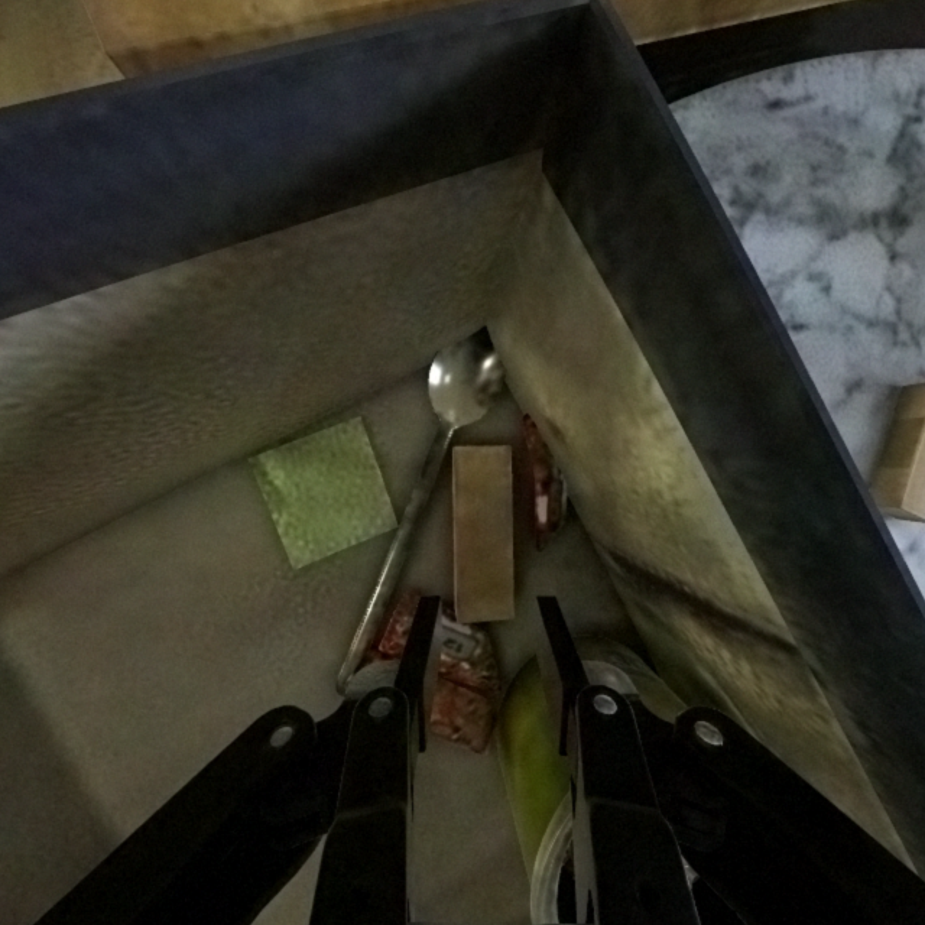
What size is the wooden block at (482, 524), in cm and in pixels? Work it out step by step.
Real span: about 7.3 cm
Endpoints: (481, 446), (484, 621)
Span in pixels = sqrt((484 - 481)^2 + (621 - 446)^2) = 175 px
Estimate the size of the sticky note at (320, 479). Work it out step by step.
Real span: about 5.1 cm
Endpoints: (304, 438), (348, 547)
Span in pixels = sqrt((348 - 304)^2 + (547 - 438)^2) = 118 px
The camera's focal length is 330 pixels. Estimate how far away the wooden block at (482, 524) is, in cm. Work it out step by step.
Depth = focal length * real span / span in pixels = 330 * 7.3 / 175 = 13.8 cm
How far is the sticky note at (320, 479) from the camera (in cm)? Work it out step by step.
Depth = focal length * real span / span in pixels = 330 * 5.1 / 118 = 14.3 cm
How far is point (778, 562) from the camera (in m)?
0.06
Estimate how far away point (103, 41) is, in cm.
8.8
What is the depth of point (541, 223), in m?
0.08
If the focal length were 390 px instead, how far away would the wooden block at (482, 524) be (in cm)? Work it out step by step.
Depth = focal length * real span / span in pixels = 390 * 7.3 / 175 = 16.3 cm
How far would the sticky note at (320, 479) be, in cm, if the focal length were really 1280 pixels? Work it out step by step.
Depth = focal length * real span / span in pixels = 1280 * 5.1 / 118 = 55.3 cm
